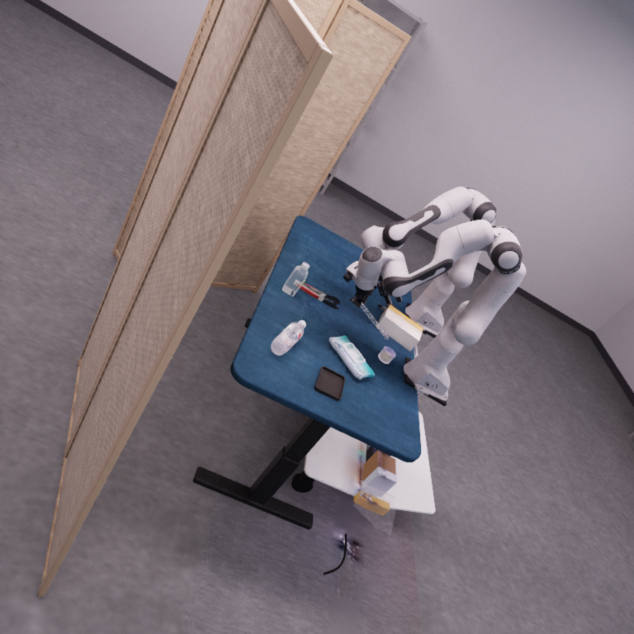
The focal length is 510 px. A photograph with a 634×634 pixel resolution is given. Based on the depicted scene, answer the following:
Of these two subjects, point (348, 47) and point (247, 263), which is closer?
point (348, 47)

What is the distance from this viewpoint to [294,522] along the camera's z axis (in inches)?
86.76

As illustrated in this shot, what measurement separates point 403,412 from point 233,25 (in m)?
1.384

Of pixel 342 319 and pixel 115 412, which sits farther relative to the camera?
pixel 342 319

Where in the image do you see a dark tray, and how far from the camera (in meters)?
(325, 378), 1.837 meters

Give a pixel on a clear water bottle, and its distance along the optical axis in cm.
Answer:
[295,332], 183.8 cm

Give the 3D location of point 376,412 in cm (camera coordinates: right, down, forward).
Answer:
(21.7, 34.6, 185.4)

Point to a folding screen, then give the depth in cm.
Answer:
(213,195), 99.7 cm

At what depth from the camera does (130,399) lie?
3.811ft

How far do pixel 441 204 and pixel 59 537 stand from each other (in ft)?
5.887

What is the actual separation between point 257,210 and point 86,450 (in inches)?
66.87

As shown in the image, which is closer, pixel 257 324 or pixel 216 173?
pixel 216 173

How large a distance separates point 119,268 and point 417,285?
43.31 inches

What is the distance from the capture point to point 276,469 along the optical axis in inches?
79.82

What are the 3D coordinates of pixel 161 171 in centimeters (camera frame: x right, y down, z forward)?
(-49.6, -46.5, 163.0)

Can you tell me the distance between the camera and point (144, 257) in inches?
59.76

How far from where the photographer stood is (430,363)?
2.062 metres

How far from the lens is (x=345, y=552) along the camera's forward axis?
2235 millimetres

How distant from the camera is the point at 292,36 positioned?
79.9cm

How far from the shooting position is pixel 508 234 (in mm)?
1783
